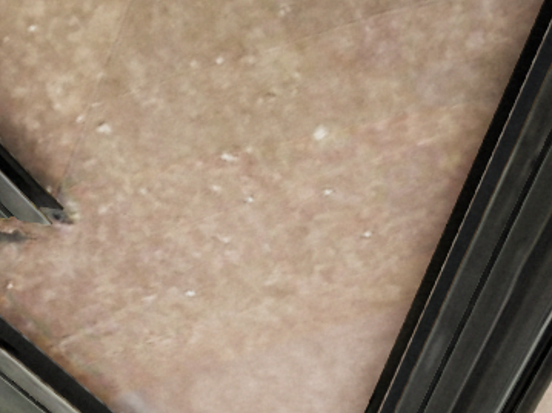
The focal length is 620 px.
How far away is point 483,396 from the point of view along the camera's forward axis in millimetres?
201

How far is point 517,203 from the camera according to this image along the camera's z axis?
17.3 cm

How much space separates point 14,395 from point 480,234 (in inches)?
6.51

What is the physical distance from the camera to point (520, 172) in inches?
6.60

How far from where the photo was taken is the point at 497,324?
189 millimetres

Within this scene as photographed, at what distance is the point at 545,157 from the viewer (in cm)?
16.6

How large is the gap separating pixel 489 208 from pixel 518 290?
3.0 cm

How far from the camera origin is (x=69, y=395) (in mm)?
231

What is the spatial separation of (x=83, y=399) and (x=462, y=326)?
0.14m

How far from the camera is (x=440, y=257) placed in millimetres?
205

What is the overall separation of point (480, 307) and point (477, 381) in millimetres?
28

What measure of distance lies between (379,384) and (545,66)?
126 millimetres

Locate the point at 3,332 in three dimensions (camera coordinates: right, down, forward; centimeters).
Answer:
(-9.5, 4.4, 22.1)

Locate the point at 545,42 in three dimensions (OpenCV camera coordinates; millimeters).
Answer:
(72, -44, 163)

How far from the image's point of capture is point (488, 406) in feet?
0.66

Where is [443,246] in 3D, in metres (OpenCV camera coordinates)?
(0.055, 0.013, 0.204)

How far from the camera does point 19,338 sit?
22.2 cm
